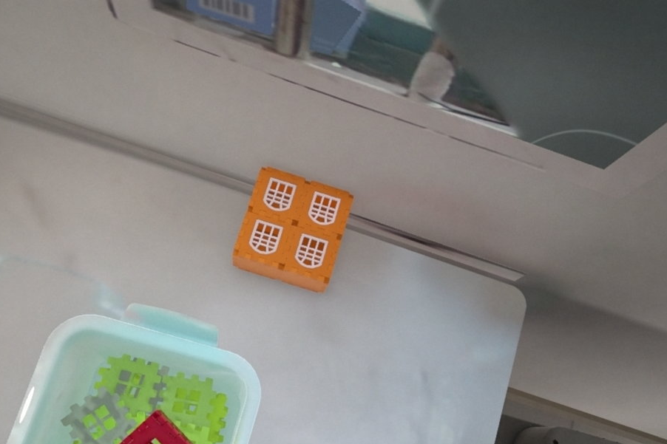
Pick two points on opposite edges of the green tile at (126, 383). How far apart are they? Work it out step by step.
Real size ≈ 5.2 cm
Edge pixels: (102, 376), (157, 392)
Size in the image = √((157 - 102)² + (392 - 376)²) = 57 px
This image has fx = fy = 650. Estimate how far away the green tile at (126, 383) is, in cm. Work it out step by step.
Distance = focal length × real size / size in the image = 650 × 5.2 / 57 = 59.3 cm
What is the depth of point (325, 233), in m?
0.65
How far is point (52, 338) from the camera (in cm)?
52.6
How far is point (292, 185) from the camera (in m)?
0.66
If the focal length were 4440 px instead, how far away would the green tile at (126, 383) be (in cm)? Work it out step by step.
Distance = focal length × real size / size in the image = 4440 × 5.2 / 57 = 405.1 cm
